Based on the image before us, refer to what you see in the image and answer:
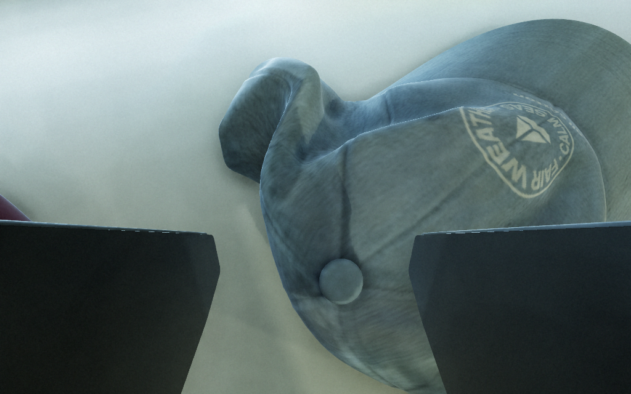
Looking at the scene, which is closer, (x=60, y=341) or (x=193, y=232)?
(x=60, y=341)

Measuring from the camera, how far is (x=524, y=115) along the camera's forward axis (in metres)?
0.160

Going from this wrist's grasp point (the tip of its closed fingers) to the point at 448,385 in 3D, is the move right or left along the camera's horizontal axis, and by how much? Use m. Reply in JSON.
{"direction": "right", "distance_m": 0.023}

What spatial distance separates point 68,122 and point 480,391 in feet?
0.806

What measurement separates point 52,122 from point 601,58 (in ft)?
1.038

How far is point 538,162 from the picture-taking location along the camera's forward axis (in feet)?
0.480

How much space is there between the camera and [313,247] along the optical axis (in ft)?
0.401

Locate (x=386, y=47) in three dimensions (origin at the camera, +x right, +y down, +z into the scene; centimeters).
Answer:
(4.9, -10.3, 25.6)

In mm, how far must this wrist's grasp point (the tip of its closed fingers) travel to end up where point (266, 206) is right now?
48

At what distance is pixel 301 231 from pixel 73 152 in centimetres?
16.1

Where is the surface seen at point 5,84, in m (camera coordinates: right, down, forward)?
(-0.189, -0.069, 0.227)

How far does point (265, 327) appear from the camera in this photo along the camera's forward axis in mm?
175

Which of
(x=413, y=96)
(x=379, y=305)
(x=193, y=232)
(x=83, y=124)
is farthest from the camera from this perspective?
(x=83, y=124)

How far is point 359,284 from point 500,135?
0.081m

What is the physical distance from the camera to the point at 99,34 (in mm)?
248

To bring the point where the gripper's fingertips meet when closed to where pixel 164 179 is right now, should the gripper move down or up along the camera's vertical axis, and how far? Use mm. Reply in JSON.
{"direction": "up", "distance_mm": 22}

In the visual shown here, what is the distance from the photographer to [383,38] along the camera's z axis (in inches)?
10.24

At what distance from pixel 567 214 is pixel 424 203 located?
0.069 metres

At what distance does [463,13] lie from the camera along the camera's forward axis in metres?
0.276

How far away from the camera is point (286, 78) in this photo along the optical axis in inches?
6.95

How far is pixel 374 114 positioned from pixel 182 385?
16.7 centimetres

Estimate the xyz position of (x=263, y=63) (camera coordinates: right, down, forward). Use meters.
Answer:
(-0.030, -0.076, 0.211)

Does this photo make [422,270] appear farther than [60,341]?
Yes

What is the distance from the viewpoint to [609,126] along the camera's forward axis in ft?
0.628

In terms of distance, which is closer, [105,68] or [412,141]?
[412,141]

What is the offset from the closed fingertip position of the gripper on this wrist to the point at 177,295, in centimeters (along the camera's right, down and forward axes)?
(-2.3, 0.4, -2.3)

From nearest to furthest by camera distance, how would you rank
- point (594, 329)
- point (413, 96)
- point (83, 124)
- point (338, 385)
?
point (594, 329)
point (338, 385)
point (413, 96)
point (83, 124)
